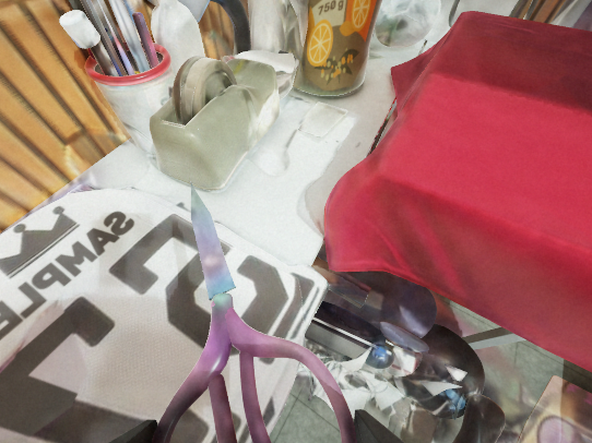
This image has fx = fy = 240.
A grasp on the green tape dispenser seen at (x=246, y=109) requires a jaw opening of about 0.108 m.
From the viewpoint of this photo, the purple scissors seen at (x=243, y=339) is 0.083 m away.
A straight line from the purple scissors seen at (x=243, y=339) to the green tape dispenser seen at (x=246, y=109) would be 0.278 m long.
